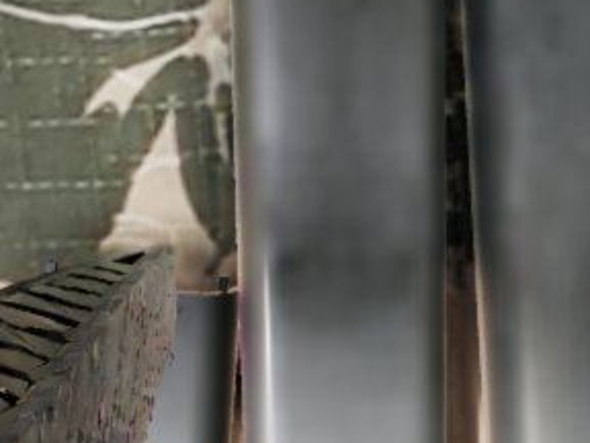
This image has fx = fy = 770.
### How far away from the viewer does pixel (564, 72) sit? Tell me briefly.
Around 12.5 centimetres.

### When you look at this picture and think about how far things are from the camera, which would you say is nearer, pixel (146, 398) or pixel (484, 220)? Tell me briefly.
Pixel (146, 398), I think.

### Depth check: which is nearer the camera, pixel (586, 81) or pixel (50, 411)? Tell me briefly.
Pixel (50, 411), by the look of it.

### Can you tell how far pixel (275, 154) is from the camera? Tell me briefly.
I'd estimate 13.1 centimetres.

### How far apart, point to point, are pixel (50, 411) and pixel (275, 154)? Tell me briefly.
My estimate is 7.7 centimetres.

